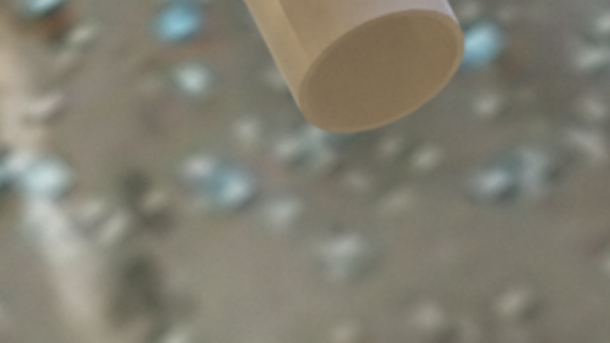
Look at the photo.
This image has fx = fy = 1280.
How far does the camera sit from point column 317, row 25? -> Its depth is about 0.150 m.
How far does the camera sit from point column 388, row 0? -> Its depth is about 0.149 m.
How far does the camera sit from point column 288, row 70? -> Its depth is about 0.155 m.
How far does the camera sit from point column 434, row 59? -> Its depth is about 0.164 m.
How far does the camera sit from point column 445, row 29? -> Its depth is about 0.160 m.
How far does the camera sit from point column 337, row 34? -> Its depth is about 0.148 m.
